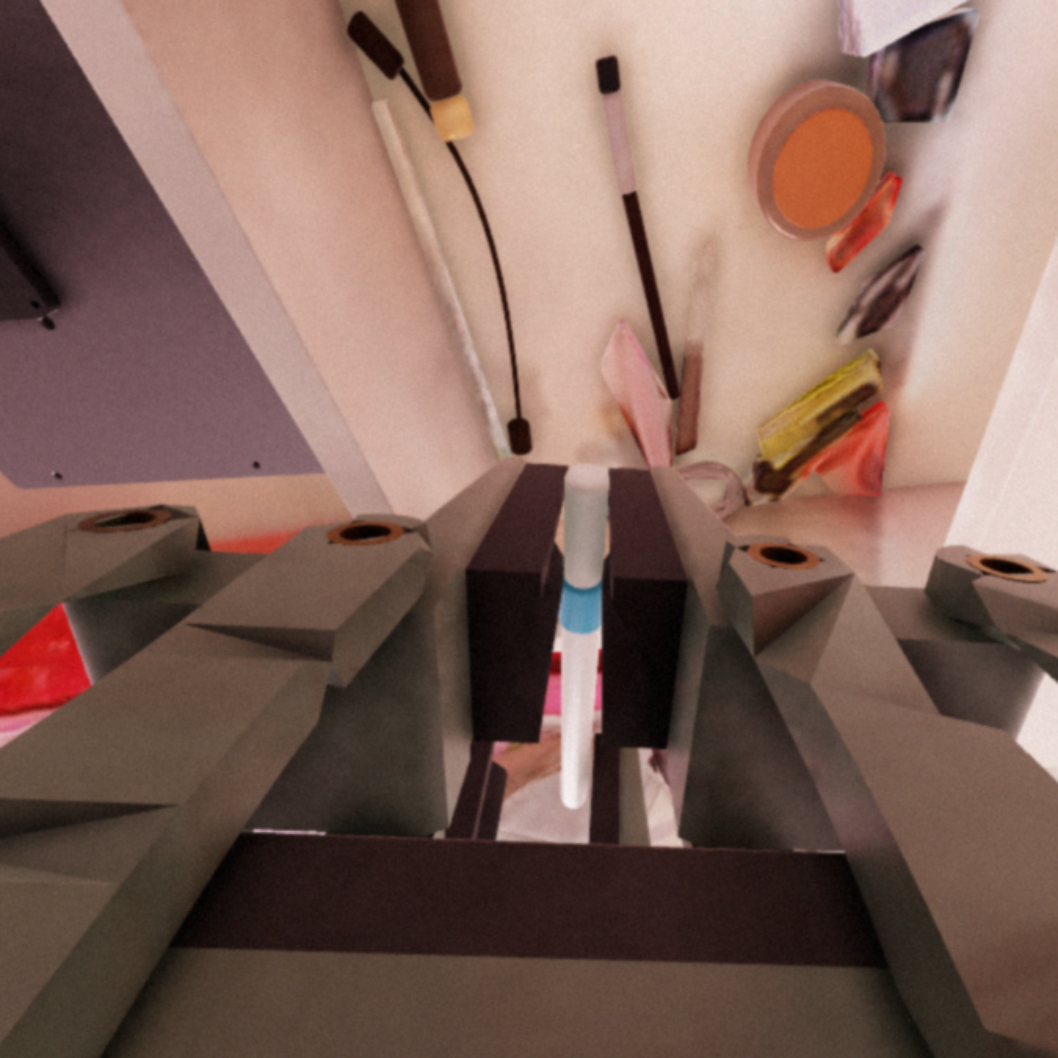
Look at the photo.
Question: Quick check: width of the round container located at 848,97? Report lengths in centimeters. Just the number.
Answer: 4.6

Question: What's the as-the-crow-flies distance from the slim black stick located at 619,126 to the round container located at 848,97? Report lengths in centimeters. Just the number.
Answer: 7.6

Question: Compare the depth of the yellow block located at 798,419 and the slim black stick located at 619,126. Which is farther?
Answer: yellow block

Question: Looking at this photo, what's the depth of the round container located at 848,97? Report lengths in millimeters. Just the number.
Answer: 178

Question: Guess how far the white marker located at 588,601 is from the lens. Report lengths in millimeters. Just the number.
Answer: 105

